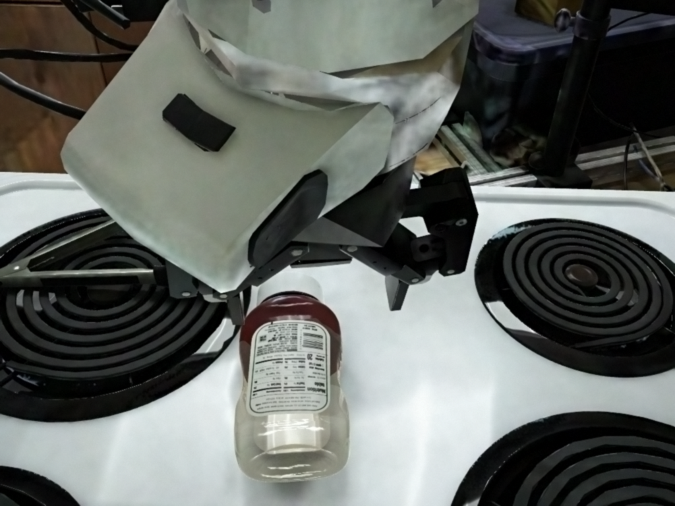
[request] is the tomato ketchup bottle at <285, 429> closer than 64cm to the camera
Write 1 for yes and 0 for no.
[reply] 1
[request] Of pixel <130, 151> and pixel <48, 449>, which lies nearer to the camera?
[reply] Pixel <130, 151> and pixel <48, 449> differ in depth, and the closer of them is pixel <130, 151>.
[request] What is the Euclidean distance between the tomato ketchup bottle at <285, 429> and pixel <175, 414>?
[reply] distance from the tomato ketchup bottle at <285, 429> to pixel <175, 414> is roughly 10.7cm
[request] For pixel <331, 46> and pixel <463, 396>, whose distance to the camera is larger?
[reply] Comparing how far pixel <331, 46> and pixel <463, 396> are from the camera, the farther is pixel <463, 396>.
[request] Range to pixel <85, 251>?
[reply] As far as I can tell, pixel <85, 251> is 55.1cm from the camera.
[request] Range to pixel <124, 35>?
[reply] As far as I can tell, pixel <124, 35> is 163.5cm from the camera.
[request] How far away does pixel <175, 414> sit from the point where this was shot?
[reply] Pixel <175, 414> appears at a camera distance of 43.9cm.
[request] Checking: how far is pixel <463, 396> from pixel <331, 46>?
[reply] The straight-line distance between pixel <463, 396> and pixel <331, 46> is 35.7cm.
